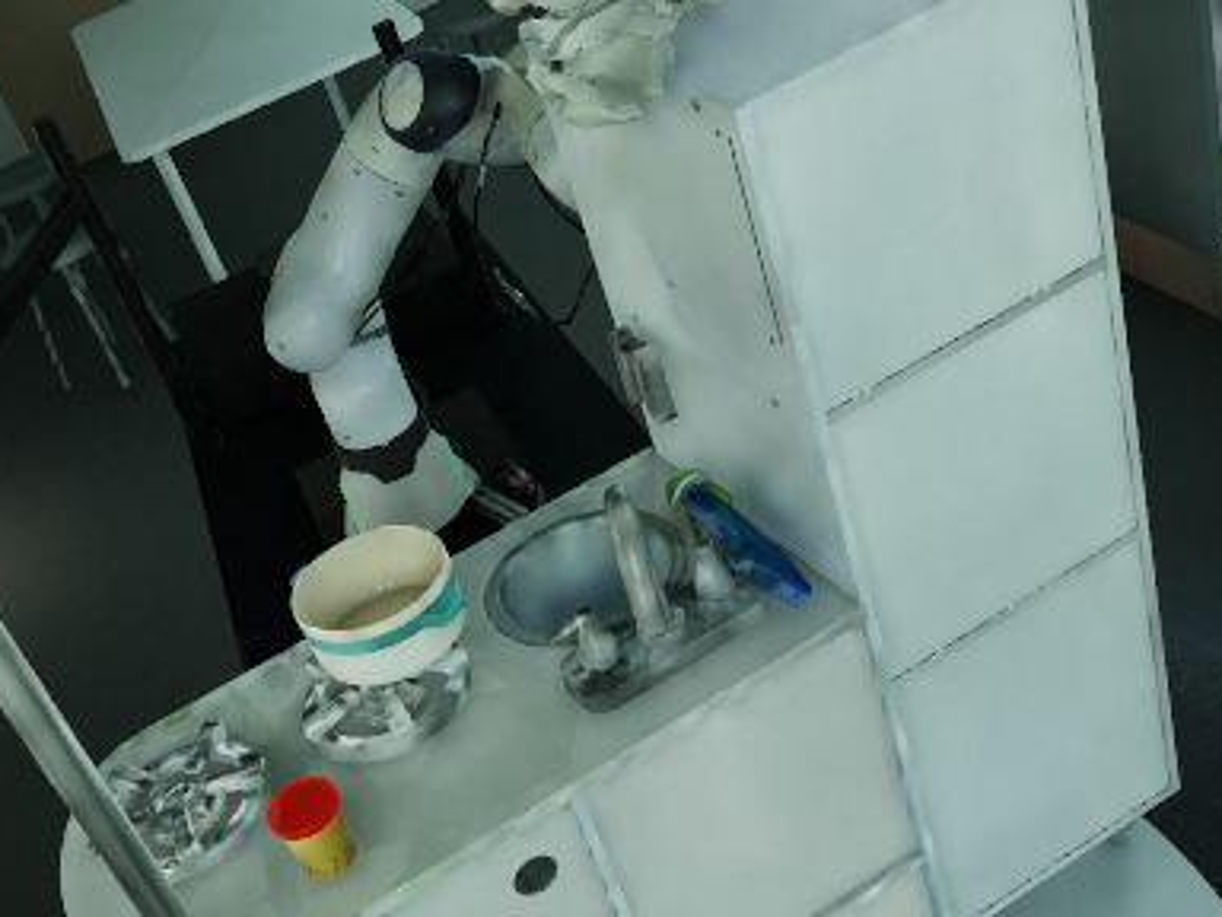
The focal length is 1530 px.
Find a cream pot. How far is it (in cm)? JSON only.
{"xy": [396, 581], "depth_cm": 122.0}
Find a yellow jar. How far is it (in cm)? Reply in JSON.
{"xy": [335, 861], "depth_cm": 101.4}
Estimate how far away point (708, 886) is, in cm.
113.5
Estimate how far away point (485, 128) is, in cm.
154.2
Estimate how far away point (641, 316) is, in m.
1.18
